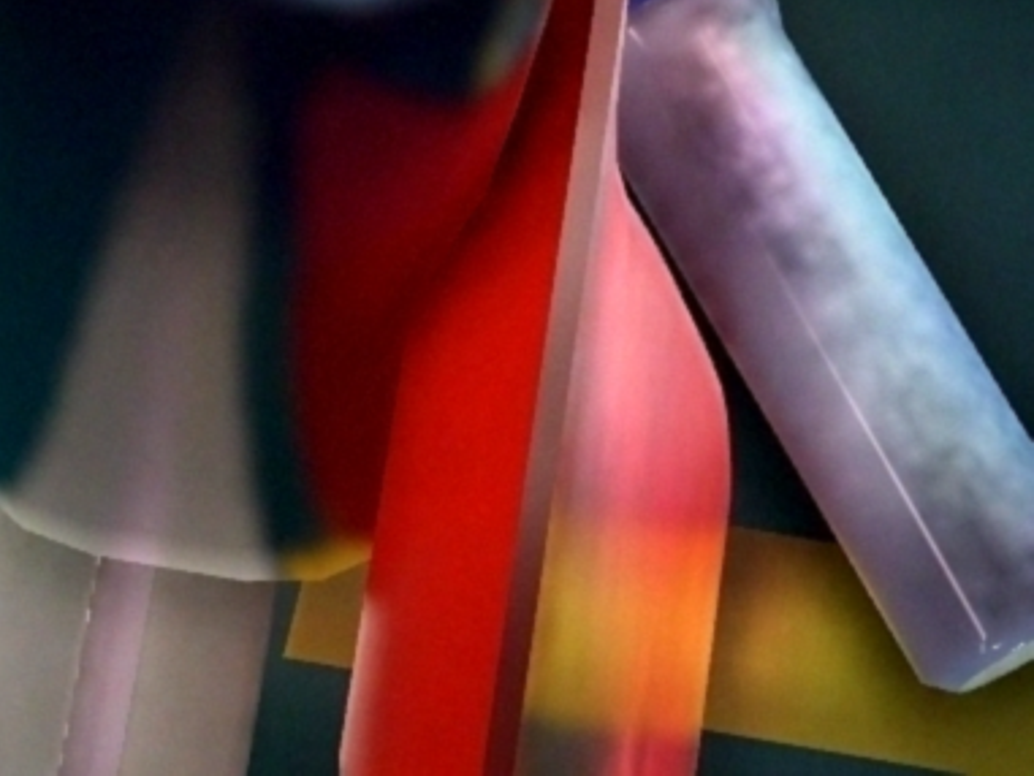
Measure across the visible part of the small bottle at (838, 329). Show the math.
True size ≈ 2.6 cm
Opposite edges: (746, 382), (933, 277)
Size in the image = √((933 - 746)² + (382 - 277)²) = 214 px
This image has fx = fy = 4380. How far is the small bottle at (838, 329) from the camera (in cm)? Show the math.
Distance = focal length × true size / size in the image = 4380 × 2.6 / 214 = 53.2 cm
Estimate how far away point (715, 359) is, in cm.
55.6
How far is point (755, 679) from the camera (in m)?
0.541
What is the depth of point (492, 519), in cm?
39.9
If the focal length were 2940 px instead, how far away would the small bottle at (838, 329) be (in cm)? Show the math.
Distance = focal length × true size / size in the image = 2940 × 2.6 / 214 = 35.7 cm
